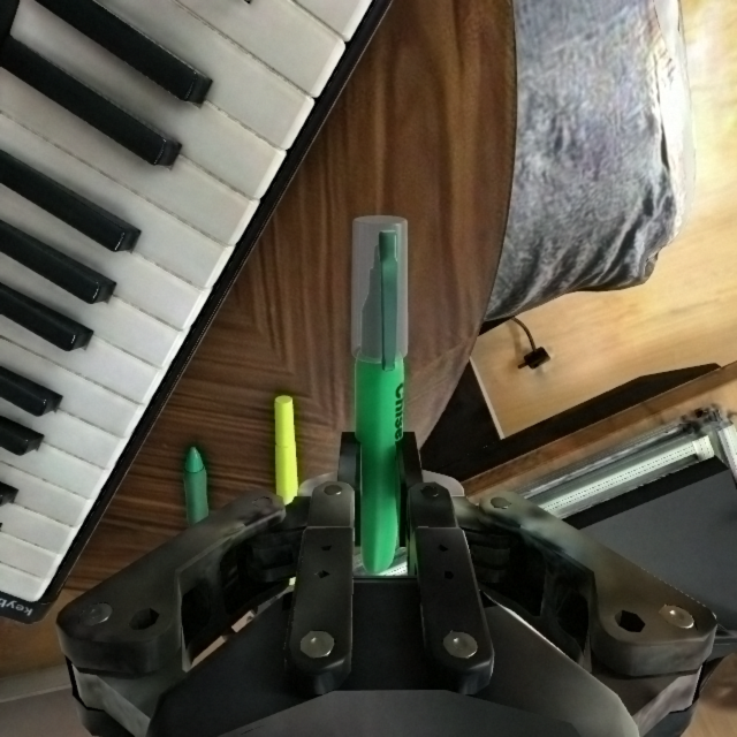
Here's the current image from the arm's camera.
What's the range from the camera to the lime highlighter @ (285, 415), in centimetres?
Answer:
25.8cm
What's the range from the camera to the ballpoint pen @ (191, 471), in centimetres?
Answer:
27.3cm
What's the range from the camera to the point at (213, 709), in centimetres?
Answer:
9.2cm
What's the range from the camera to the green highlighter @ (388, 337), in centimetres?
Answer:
16.5cm
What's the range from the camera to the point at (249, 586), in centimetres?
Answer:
14.8cm
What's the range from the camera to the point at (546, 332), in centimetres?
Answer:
127.4cm
